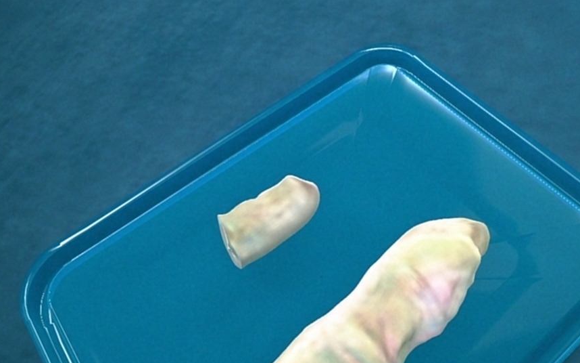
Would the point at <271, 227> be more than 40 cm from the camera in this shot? no
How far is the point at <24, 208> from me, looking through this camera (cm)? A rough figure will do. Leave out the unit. 24
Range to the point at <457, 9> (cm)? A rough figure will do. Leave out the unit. 26
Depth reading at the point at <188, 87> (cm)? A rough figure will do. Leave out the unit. 26
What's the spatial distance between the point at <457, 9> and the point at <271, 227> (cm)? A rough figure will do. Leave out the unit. 11
